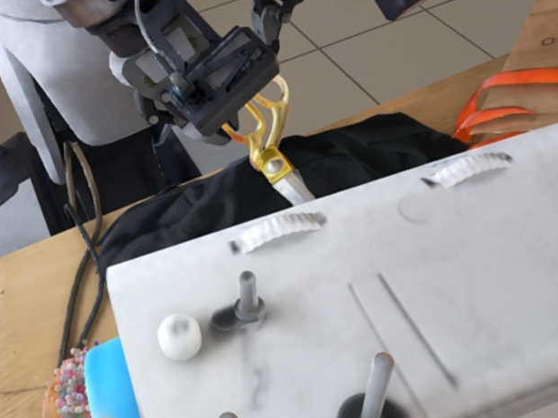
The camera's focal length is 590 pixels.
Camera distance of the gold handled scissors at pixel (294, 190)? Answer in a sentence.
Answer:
The range from the camera to the gold handled scissors at pixel (294, 190) is 0.463 m.
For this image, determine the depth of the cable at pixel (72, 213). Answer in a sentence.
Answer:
The distance from the camera to the cable at pixel (72, 213) is 0.595 m.
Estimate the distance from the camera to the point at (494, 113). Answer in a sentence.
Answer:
The point at (494, 113) appears at a camera distance of 0.573 m.
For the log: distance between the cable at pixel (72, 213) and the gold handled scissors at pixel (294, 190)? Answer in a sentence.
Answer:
Taking depth into account, the cable at pixel (72, 213) and the gold handled scissors at pixel (294, 190) are 0.260 m apart.
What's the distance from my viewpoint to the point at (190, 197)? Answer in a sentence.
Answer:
Looking through the camera, the point at (190, 197) is about 0.575 m away.
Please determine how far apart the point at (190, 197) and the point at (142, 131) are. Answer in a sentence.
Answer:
Taking depth into account, the point at (190, 197) and the point at (142, 131) are 0.550 m apart.
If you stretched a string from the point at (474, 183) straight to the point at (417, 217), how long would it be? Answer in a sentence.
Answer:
Measured point to point, the point at (474, 183) and the point at (417, 217) are 0.030 m apart.
